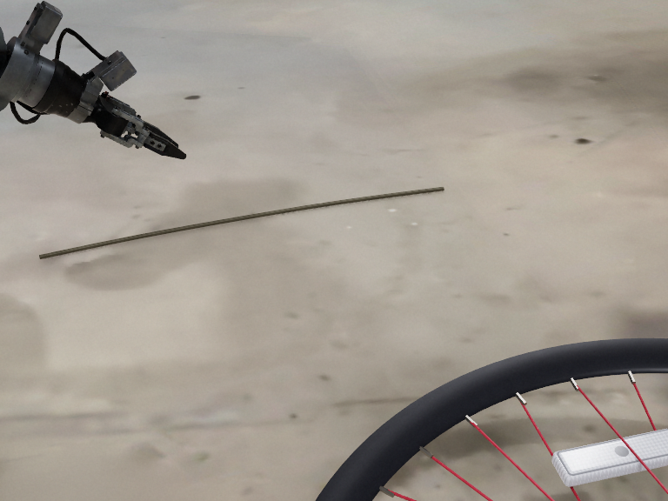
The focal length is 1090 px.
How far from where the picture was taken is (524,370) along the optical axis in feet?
2.737

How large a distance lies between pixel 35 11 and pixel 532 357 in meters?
0.785

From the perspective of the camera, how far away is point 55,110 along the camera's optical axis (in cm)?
134.3

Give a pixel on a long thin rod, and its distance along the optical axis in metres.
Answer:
(134, 237), 1.470 metres

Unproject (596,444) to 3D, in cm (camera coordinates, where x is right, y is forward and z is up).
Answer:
(18.7, 77.9, -13.8)

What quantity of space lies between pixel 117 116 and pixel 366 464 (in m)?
0.733

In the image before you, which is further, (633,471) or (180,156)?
(180,156)

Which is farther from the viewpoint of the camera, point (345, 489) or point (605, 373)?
point (605, 373)

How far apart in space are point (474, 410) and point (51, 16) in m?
0.770

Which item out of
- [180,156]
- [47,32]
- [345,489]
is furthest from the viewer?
[180,156]

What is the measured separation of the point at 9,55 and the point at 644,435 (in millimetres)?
880

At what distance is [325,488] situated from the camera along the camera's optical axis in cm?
73.8

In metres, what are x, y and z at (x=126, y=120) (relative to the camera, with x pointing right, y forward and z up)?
(-0.260, 1.369, 0.163)

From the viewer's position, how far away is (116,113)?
4.431 ft

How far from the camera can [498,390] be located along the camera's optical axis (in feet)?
2.691

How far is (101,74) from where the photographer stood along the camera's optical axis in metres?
1.350

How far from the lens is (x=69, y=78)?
1.335 meters

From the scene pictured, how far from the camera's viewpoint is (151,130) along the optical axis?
1.442m

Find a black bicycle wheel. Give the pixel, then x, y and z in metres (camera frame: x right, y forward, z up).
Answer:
[552,365], at (0.168, 0.840, -0.088)
